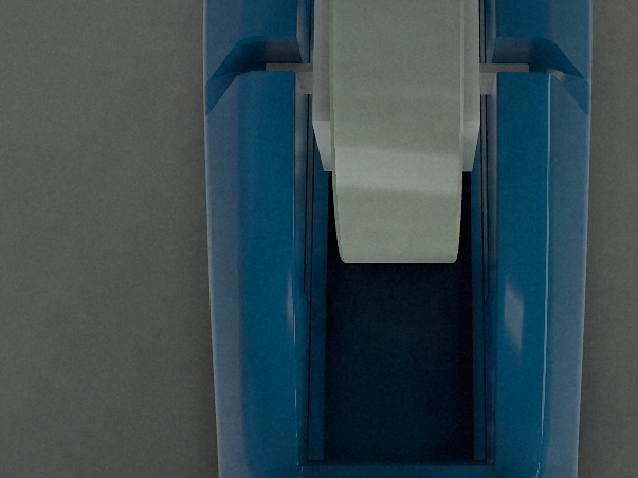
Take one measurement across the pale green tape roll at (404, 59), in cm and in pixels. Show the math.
Actual size ≈ 1.4 cm
Edge pixels: (330, 119), (463, 119)
Size in the image = 463 - 330 = 133 px
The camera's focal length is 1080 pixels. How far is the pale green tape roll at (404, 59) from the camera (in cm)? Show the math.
Distance from the camera = focal length × actual size / size in the image = 1080 × 1.4 / 133 = 11.4 cm
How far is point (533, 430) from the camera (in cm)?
12.9
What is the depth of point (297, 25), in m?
0.127
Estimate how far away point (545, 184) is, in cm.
12.6
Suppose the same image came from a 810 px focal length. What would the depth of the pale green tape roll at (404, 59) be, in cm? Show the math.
Distance from the camera = focal length × actual size / size in the image = 810 × 1.4 / 133 = 8.5 cm
